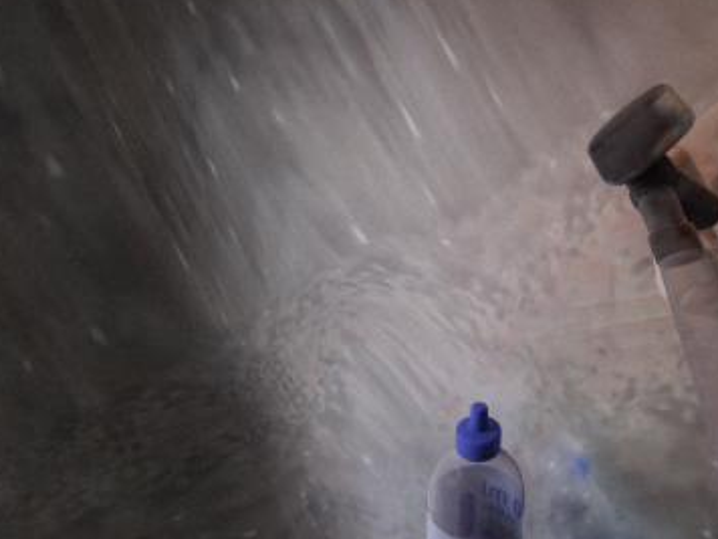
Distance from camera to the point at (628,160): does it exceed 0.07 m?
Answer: yes
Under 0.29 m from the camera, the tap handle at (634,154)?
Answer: yes
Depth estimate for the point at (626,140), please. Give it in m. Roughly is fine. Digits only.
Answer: 0.15
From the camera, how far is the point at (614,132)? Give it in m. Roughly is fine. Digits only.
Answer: 0.16
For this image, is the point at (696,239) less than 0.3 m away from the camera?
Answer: yes
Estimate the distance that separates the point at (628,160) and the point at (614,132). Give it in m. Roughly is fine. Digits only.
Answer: 0.01
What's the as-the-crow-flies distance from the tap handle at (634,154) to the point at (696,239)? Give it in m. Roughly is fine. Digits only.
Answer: 0.04
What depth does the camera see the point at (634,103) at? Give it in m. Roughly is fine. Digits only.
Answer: 0.15
